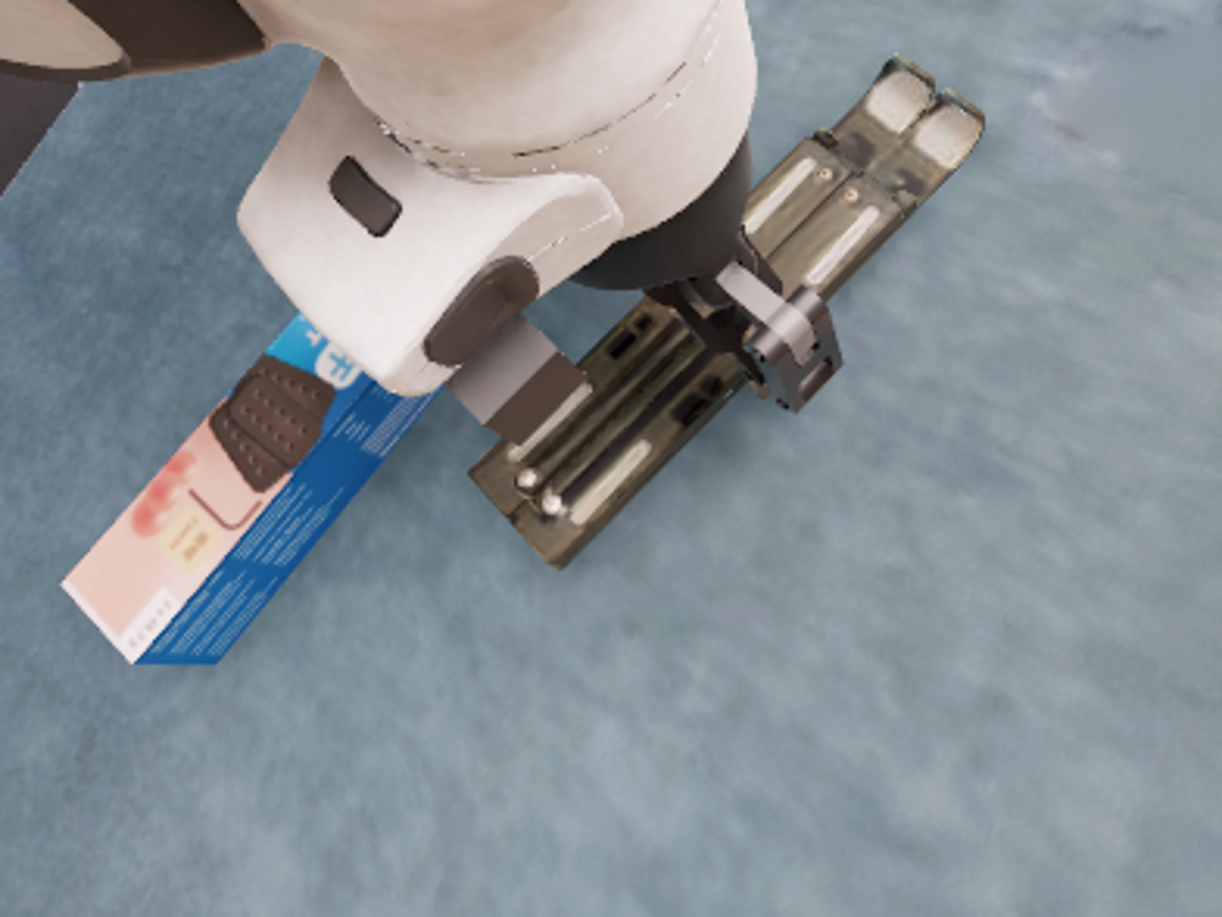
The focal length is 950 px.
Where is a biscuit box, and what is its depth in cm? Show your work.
Pixel: (307, 438)
Edge pixels: (187, 440), (314, 545)
Apparent size = √((314 - 187)² + (545 - 440)²) = 165 px
Physical size ≈ 6.8 cm
Distance from the camera = focal length × physical size / apparent size = 950 × 6.8 / 165 = 39.2 cm
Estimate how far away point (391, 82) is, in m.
0.178
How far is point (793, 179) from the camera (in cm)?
41.0
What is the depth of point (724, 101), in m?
0.213
